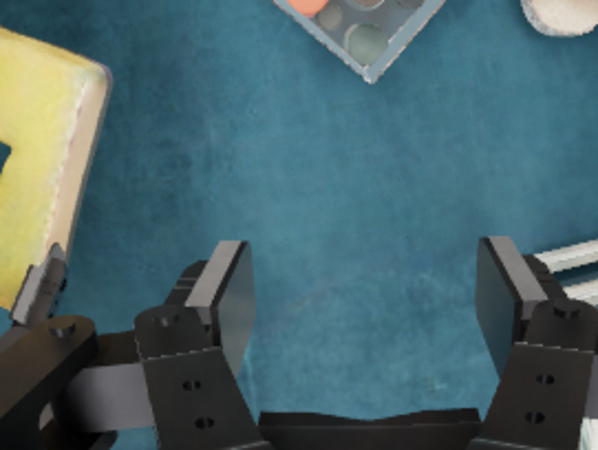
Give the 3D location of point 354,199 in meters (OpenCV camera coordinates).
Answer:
(0.037, -0.017, 0.442)

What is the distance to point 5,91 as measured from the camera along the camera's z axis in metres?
0.231

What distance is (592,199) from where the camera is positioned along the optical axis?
436 millimetres

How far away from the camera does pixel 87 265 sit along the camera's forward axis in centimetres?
46.6

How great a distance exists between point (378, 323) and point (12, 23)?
13.28 inches

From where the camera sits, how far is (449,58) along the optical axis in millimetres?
410

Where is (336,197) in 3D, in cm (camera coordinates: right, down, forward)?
(2.5, -1.9, 44.2)

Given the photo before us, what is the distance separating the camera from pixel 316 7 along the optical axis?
0.366 m

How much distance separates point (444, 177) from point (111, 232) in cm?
23.7

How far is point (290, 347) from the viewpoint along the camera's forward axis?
478mm

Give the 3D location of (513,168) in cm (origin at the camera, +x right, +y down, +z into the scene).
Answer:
(14.7, -3.7, 43.1)

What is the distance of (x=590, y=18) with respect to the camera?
38.7cm

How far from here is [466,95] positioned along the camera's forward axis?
417 millimetres

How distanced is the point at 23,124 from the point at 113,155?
207 mm

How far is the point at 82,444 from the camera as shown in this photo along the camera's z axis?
4.37 inches
